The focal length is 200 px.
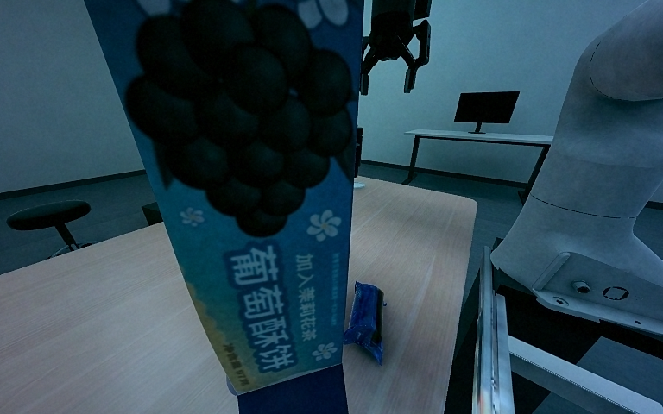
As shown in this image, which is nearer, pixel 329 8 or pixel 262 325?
pixel 329 8

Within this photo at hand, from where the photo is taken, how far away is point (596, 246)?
11.00 inches

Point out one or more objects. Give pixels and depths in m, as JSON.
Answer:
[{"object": "stool", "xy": [55, 217], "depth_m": 1.215}, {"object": "dark blue snack pack", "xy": [371, 337], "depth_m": 0.251}]

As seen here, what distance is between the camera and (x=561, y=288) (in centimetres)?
30.8

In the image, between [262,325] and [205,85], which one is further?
[262,325]

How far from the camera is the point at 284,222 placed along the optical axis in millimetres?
65

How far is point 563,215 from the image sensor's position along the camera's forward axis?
0.29 m

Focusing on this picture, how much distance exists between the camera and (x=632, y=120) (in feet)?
0.86

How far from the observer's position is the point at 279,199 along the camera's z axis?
6.1cm

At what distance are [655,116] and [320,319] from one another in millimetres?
473

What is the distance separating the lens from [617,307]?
0.29 m

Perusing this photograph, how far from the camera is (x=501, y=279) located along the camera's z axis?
346 mm

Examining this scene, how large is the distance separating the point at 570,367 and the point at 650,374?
131.0 centimetres

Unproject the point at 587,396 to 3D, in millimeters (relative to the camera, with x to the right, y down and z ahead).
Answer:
(286, 211, 228)

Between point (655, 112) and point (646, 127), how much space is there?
0.02 metres

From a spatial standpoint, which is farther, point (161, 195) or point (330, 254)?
point (330, 254)

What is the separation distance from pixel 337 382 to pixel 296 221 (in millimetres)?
94

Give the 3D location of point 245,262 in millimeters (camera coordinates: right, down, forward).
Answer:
(-28, 18, 67)
